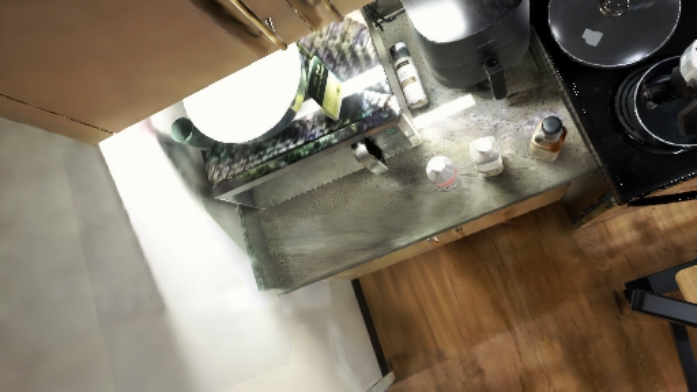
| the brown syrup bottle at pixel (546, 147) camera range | 45.8 inches. |
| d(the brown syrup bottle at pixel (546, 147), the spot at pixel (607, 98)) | 7.9 inches. |
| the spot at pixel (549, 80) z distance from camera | 51.2 inches. |
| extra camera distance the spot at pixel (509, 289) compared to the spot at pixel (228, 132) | 35.4 inches. |
